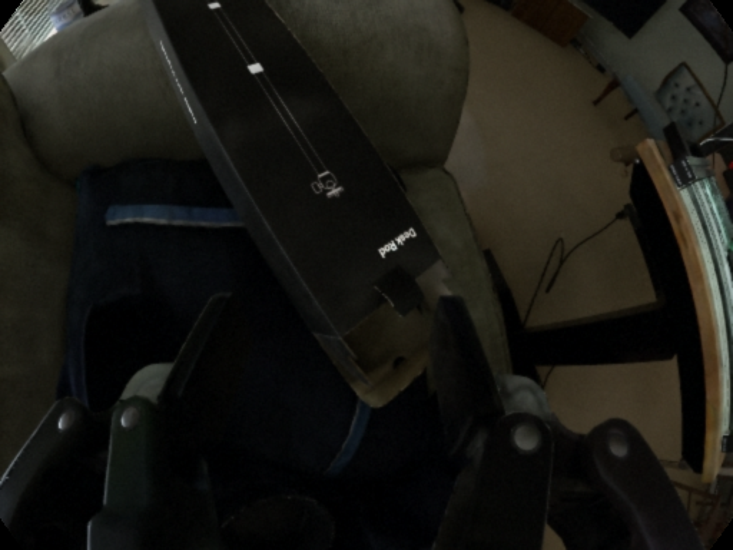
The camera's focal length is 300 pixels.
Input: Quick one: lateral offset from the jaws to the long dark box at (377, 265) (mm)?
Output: 15mm to the right
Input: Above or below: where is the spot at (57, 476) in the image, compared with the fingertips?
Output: Below
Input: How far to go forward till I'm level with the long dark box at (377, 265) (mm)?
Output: 79mm
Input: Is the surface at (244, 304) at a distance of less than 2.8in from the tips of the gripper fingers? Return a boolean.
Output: False
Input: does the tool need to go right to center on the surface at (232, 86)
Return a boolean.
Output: False
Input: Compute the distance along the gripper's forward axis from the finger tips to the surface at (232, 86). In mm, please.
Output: 119mm
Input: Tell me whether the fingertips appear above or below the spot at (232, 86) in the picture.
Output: Below
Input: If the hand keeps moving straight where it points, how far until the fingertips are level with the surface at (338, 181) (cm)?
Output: 10.3cm
